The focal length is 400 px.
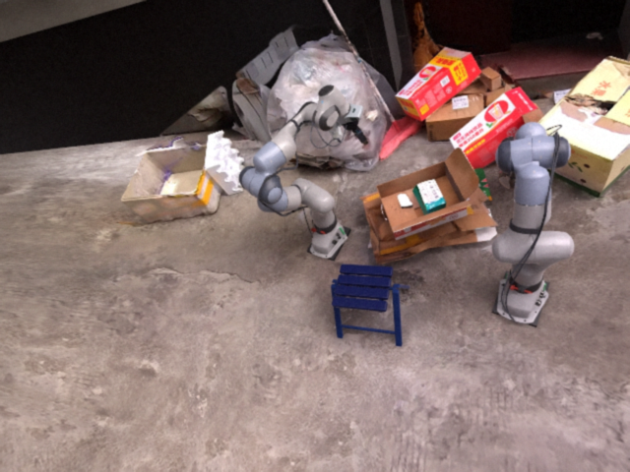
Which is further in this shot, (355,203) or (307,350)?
(355,203)

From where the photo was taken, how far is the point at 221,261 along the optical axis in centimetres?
232.6

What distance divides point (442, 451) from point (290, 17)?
2154 millimetres

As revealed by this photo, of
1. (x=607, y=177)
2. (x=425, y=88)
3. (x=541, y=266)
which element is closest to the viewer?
(x=541, y=266)

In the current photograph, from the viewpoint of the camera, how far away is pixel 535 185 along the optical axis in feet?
4.101

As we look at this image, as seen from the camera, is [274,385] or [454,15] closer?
[274,385]

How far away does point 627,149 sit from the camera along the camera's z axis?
60.62 inches

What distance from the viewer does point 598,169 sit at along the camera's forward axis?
1.635 metres

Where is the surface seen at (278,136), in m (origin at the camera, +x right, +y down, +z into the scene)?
(-0.149, -0.404, 1.608)

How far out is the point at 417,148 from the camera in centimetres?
228.5

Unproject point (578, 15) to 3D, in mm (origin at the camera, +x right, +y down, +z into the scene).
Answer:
(1486, -1247, 2243)

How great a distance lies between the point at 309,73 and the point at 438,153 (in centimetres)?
83.1

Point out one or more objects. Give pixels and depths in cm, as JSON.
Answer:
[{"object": "foam box", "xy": [177, 195], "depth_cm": 239.7}, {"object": "white foam tray", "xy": [227, 170], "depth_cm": 253.5}, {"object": "blue stool", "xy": [377, 288], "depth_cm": 162.6}, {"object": "pink broom", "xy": [399, 126], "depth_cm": 235.2}]

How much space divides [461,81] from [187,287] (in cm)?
189.9

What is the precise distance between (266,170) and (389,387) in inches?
40.00

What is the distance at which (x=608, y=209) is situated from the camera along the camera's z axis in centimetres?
174.1

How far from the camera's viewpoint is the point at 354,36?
213.7cm

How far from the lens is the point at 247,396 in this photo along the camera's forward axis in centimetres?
181.1
